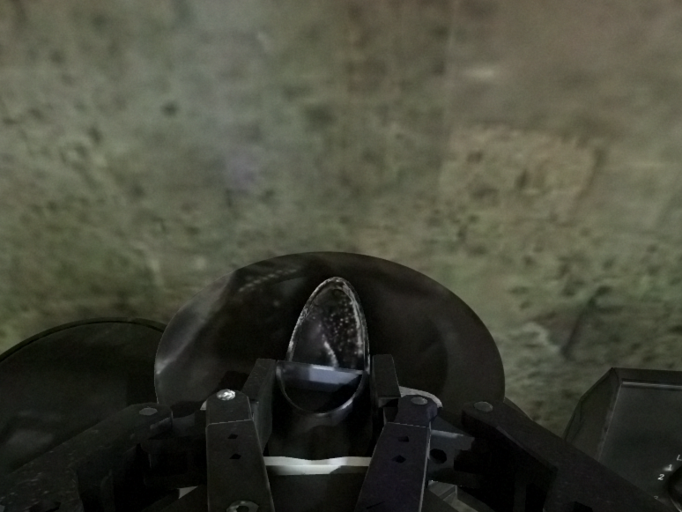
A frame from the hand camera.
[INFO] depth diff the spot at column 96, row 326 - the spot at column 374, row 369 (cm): 17.8
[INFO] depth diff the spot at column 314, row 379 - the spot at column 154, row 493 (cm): 5.1
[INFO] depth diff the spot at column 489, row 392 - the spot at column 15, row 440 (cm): -7.2
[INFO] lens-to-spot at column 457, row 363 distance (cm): 21.7
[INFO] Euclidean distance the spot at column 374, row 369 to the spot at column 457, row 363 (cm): 5.8
